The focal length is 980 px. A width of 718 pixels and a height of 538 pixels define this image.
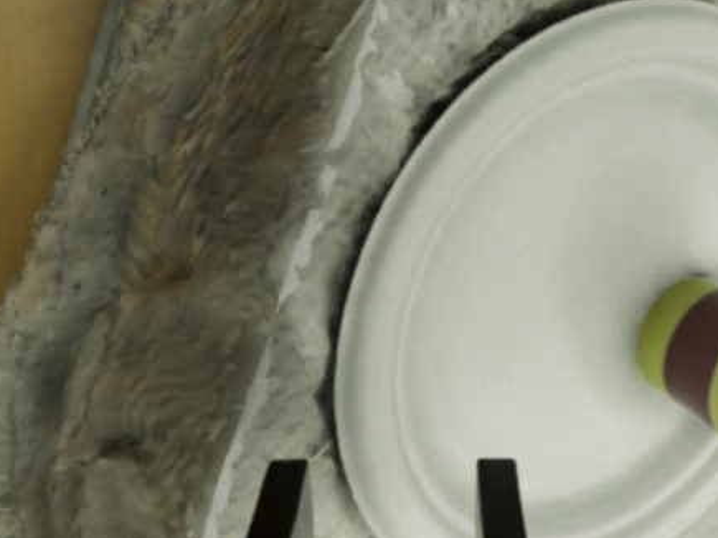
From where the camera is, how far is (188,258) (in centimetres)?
26.0

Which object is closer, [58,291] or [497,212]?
[497,212]

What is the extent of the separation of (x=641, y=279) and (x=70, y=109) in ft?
0.662

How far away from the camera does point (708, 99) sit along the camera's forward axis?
0.862 feet

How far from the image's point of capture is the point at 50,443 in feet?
1.015

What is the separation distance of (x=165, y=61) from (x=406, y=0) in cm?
8.8

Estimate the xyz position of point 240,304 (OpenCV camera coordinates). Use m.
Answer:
(-0.027, 0.008, 0.229)

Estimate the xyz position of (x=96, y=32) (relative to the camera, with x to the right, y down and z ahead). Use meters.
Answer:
(-0.089, -0.081, 0.343)

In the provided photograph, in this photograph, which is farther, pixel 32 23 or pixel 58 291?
pixel 32 23

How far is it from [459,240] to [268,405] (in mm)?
63

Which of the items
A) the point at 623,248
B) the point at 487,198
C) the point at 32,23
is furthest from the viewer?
the point at 32,23

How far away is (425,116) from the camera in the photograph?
223 millimetres

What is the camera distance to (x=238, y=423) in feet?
0.753

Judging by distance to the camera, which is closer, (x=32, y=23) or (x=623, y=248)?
(x=623, y=248)

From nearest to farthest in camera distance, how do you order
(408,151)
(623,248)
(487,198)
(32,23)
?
(408,151)
(487,198)
(623,248)
(32,23)

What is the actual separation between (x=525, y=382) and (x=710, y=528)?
10.6cm

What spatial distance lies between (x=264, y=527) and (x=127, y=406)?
108 millimetres

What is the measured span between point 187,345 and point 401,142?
0.240 feet

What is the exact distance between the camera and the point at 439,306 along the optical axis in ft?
0.823

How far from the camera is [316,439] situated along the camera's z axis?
238mm

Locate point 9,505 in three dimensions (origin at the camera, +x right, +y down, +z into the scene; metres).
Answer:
(-0.105, 0.072, 0.307)

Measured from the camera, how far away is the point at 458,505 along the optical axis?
0.264m

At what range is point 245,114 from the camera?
23.7 centimetres
